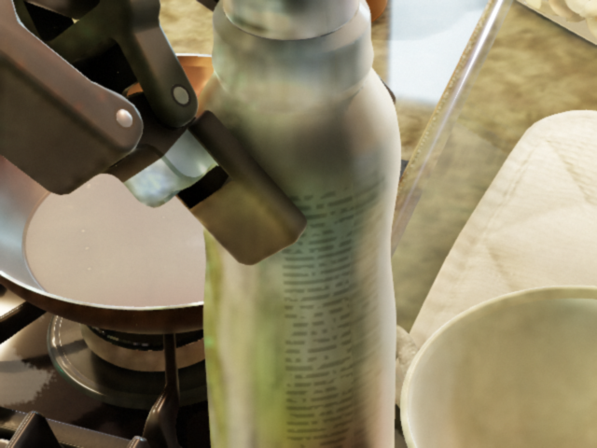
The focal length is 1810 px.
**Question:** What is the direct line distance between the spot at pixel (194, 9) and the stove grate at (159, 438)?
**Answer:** roughly 43.6 cm

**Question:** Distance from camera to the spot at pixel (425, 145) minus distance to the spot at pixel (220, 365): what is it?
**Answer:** roughly 28.5 cm

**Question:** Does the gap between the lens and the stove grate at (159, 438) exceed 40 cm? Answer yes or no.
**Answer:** yes

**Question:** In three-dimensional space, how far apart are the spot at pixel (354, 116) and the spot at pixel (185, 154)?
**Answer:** roughly 4.3 cm

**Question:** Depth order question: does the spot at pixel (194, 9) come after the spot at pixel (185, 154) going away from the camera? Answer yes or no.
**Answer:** yes

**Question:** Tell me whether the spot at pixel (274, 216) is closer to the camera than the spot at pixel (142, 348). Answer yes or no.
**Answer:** yes

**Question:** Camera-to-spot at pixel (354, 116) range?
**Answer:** roughly 42.8 cm

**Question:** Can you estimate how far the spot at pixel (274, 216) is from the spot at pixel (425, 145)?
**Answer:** roughly 34.3 cm

